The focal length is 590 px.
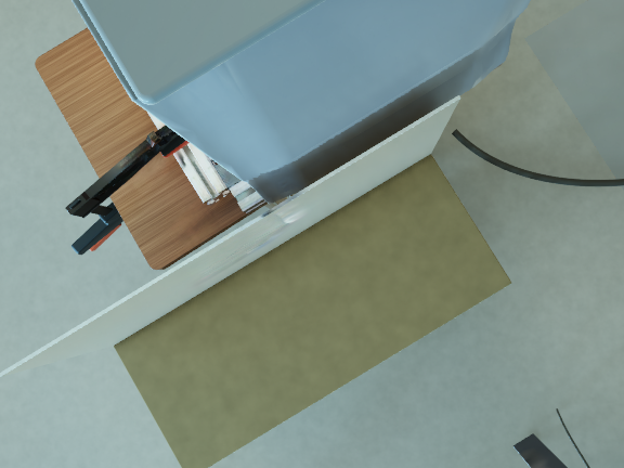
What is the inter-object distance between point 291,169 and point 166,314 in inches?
16.45

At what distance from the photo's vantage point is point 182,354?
1.001 metres

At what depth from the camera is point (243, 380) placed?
988 millimetres

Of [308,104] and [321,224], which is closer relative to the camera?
[308,104]

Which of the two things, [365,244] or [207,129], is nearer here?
[207,129]

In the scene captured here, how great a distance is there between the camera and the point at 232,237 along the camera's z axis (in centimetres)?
70.2

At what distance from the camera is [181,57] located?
37.0cm

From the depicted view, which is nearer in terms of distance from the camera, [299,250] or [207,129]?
[207,129]

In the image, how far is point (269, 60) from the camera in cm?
41.1

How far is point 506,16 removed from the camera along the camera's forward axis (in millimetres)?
626

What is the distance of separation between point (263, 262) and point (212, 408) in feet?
0.842

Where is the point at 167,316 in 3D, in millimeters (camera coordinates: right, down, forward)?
(-243, 140, 1008)

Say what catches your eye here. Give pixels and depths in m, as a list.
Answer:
- olive-brown rectangular slab (259,366): 0.987 m

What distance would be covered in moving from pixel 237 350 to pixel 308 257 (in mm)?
195

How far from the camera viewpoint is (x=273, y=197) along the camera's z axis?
785 millimetres

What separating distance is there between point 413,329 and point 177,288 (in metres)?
0.390

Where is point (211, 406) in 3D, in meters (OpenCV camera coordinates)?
(-0.166, 0.287, 0.990)

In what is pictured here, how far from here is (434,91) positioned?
739 millimetres
